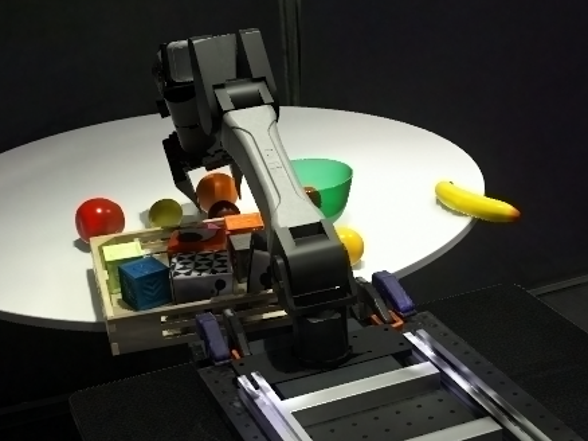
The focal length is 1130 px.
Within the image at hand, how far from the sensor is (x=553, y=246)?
311.1 cm

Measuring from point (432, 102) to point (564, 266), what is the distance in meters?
0.672

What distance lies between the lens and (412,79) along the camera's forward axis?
9.057 ft

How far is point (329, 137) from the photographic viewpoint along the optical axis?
7.254 ft

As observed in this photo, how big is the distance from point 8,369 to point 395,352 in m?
1.603

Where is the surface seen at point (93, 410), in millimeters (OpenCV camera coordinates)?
(-227, 215, 1274)

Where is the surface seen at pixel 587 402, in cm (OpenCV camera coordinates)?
(31.3, 19.4, 122.7)

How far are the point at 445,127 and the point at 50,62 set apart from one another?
3.260 feet

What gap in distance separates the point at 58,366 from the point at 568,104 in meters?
1.456

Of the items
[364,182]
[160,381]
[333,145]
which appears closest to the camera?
[160,381]

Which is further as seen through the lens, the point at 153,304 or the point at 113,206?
the point at 113,206

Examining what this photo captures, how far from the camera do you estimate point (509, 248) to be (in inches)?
120.16

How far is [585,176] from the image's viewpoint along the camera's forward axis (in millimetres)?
3073

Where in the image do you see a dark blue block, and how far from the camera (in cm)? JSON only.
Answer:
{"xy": [138, 276], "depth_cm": 152.8}

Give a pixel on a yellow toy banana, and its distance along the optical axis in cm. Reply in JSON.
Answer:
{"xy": [462, 196], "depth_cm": 179.5}

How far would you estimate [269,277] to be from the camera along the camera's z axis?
4.966ft

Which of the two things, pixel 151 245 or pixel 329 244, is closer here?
pixel 329 244

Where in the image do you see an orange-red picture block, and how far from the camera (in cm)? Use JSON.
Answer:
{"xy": [203, 238], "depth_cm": 156.9}

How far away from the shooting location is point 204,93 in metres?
1.394

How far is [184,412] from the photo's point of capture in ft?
4.133
